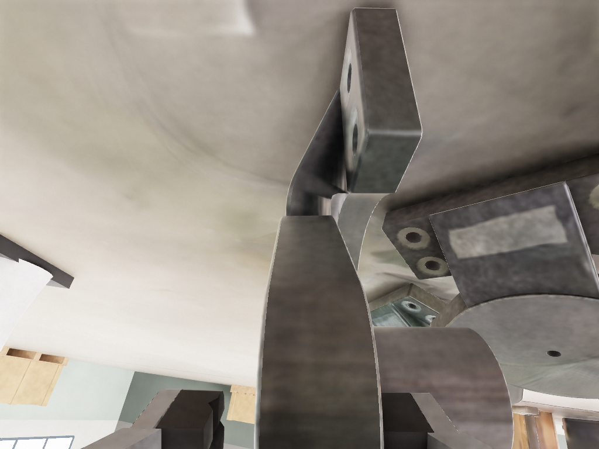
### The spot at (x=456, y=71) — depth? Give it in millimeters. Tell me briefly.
Somewhere near 147mm.

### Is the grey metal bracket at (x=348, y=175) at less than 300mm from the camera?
Yes

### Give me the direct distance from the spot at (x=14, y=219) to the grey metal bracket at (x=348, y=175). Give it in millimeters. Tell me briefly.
Looks like 417mm.

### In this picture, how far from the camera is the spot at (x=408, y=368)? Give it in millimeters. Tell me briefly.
Maybe 114mm.

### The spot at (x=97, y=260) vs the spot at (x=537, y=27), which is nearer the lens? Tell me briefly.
The spot at (x=537, y=27), by the look of it.

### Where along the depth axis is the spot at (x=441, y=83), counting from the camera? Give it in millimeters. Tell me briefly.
About 153mm from the camera.

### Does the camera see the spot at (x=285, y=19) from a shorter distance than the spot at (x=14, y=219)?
Yes

